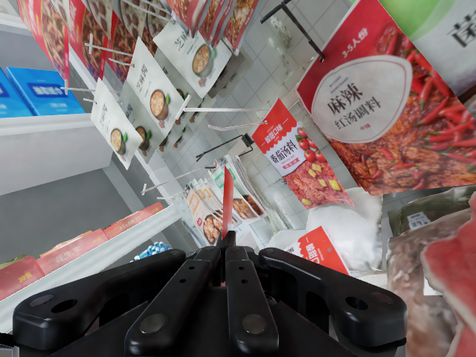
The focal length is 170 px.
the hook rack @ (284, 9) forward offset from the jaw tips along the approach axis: 0.03m
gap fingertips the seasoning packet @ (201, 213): 0.31m
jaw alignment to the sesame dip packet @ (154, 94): Left: 0.18m and up: 0.24m
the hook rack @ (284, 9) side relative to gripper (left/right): Right
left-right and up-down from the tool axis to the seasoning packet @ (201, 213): Left: 0.08m and down: 0.03m
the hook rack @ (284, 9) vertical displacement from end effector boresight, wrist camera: Up: 0.22m
